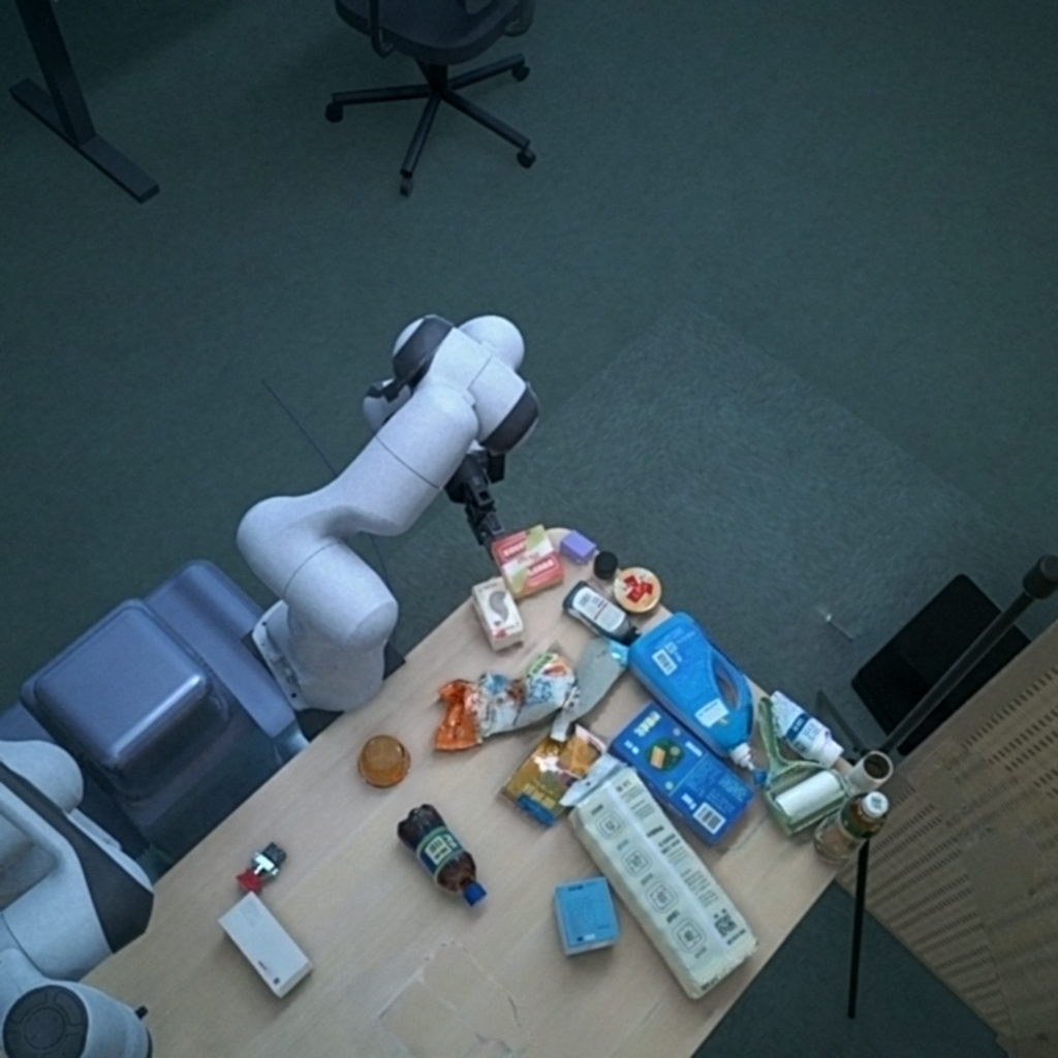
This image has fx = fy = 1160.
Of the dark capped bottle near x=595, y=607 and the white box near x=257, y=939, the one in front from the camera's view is the white box.
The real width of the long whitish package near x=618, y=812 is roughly 0.13 metres.
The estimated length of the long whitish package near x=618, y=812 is 0.34 metres.
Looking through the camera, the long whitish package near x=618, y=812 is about 1.67 metres away.
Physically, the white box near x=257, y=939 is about 0.13 metres in length.
